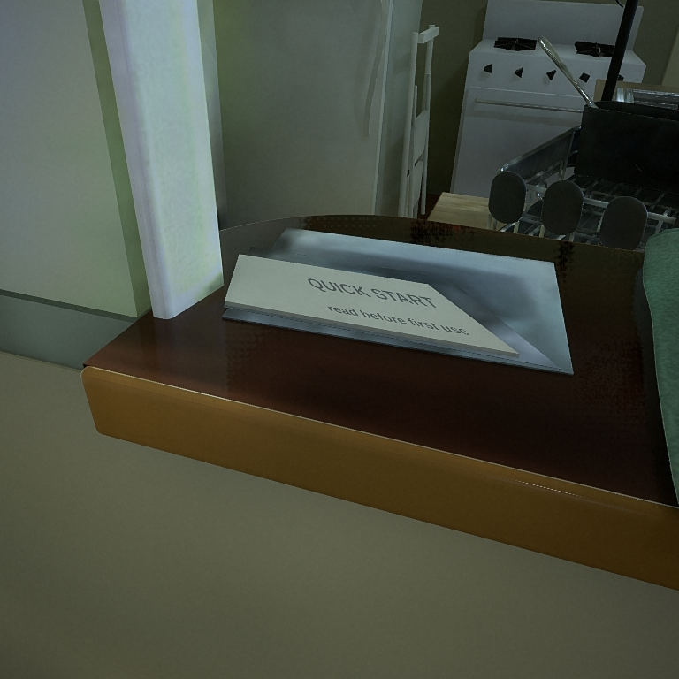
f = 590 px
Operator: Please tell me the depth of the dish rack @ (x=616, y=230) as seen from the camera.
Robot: 22.5 inches
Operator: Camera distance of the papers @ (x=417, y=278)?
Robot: 13.6 inches
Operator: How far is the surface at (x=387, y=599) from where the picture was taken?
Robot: 13.8 inches
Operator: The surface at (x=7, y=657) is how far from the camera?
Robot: 22.8 inches
